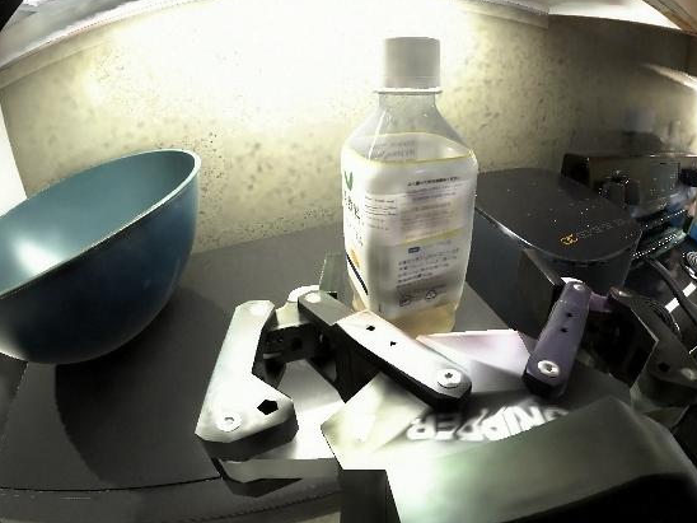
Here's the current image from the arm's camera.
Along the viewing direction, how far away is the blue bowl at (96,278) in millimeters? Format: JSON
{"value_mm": 174}
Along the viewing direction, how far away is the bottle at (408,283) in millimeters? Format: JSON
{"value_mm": 166}
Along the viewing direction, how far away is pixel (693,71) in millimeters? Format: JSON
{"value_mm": 566}
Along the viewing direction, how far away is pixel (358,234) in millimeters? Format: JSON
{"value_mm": 166}
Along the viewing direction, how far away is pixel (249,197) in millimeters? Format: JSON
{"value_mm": 453}
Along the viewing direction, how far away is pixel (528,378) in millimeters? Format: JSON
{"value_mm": 70}
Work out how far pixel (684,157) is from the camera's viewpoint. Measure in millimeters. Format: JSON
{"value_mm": 601}
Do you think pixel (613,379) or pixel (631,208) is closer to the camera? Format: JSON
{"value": "pixel (613,379)"}
